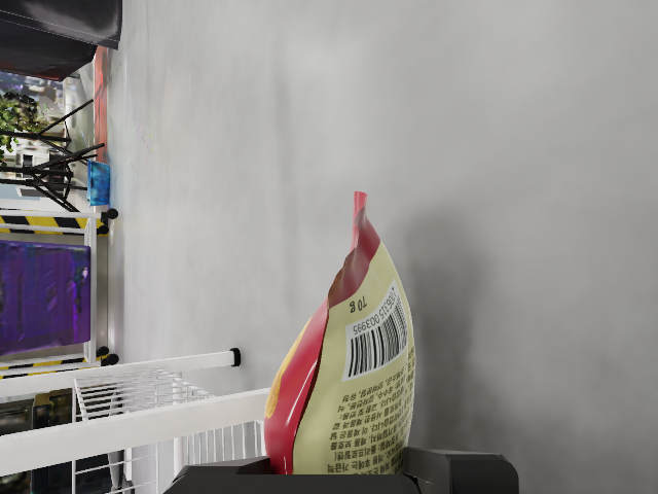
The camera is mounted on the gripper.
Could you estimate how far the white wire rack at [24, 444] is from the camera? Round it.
0.19m
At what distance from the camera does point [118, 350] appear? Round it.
1.50m
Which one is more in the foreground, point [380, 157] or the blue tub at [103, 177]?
point [380, 157]
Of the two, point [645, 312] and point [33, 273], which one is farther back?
point [33, 273]
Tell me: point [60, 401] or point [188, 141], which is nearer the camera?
point [188, 141]
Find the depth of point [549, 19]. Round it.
0.19m
